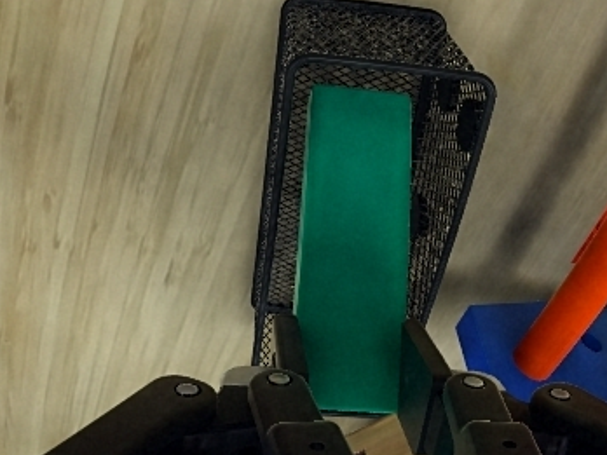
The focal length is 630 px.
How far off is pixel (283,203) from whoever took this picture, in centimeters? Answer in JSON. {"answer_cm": 26.1}
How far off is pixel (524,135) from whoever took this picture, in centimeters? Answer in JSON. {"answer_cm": 24.6}
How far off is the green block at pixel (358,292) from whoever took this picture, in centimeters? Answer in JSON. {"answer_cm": 16.7}
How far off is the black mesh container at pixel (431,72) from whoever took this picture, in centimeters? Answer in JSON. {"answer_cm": 16.4}
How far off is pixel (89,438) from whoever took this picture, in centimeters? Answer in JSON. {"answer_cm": 9.6}
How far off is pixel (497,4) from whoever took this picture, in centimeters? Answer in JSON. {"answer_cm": 21.3}
